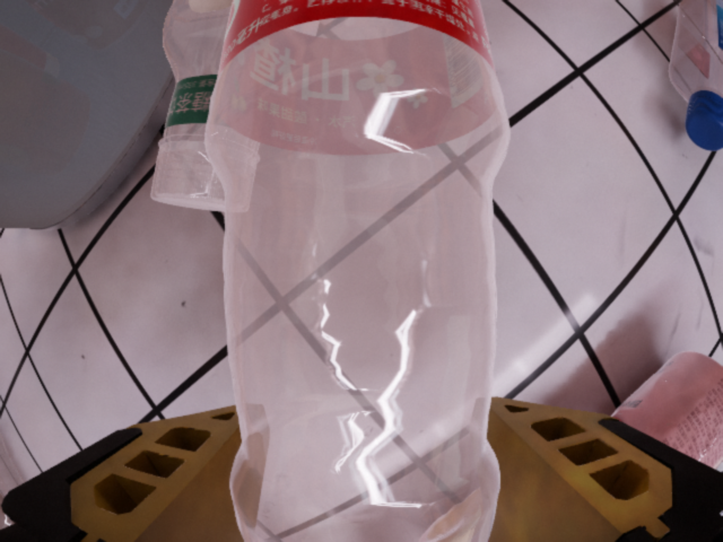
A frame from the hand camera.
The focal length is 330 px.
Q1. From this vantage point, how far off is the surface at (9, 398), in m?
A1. 0.160 metres.

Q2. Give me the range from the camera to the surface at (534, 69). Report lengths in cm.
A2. 13.6 centimetres.

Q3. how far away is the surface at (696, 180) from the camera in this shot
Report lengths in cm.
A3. 13.0 centimetres.

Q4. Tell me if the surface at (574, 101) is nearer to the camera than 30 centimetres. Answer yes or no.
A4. Yes.

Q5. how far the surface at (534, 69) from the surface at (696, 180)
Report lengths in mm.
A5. 131 millimetres.

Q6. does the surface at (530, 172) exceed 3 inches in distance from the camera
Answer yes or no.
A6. Yes.

